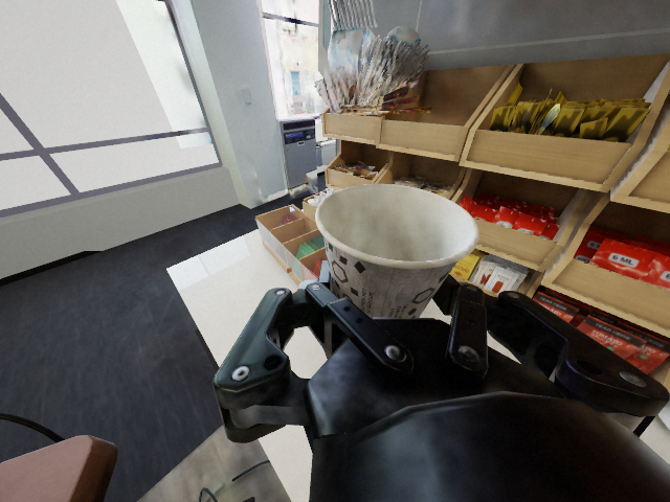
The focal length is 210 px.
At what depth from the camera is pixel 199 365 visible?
3.909 feet

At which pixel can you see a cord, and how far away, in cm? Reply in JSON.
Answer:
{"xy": [50, 435], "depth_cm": 39.9}

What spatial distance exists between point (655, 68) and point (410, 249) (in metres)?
0.428

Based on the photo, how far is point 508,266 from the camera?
40.3 cm

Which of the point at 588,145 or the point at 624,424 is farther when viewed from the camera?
the point at 588,145

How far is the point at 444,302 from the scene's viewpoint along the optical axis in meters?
0.134

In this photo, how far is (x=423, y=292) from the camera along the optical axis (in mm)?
109

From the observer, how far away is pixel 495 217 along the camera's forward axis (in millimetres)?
380

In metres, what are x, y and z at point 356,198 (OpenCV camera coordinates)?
(0.016, -0.039, 0.155)

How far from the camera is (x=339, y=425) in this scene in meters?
0.057

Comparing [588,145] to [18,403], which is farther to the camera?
[18,403]

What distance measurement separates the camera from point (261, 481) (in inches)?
33.06

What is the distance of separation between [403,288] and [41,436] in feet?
5.922

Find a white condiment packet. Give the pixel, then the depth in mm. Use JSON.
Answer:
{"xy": [501, 282], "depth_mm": 400}

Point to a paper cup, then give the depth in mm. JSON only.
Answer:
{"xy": [409, 242], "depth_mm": 167}

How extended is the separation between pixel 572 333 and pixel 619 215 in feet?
1.385

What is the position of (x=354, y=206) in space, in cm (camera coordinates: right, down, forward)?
(1.4, -3.3, 15.8)

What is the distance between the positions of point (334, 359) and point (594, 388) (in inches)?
3.29

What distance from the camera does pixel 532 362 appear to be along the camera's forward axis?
0.321 feet

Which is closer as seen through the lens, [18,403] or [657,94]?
[657,94]
